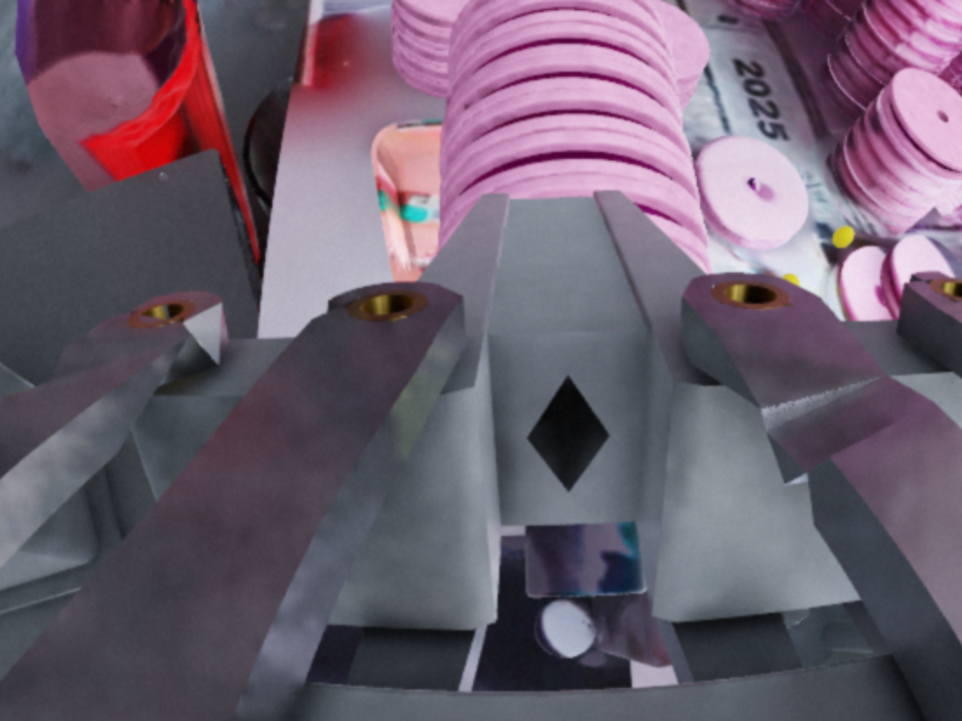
The move that takes the tool tip to the spot at x=611, y=659, in its own frame, is 1 inch to the right, 9 inches down and 4 inches forward.
Along the tool axis, the spot at x=861, y=156 sits beyond the tool tip by 13 inches.
The distance from the fingertips to the spot at x=414, y=133 is 13 inches.
The spot at x=861, y=156 is positioned to the gripper's right.
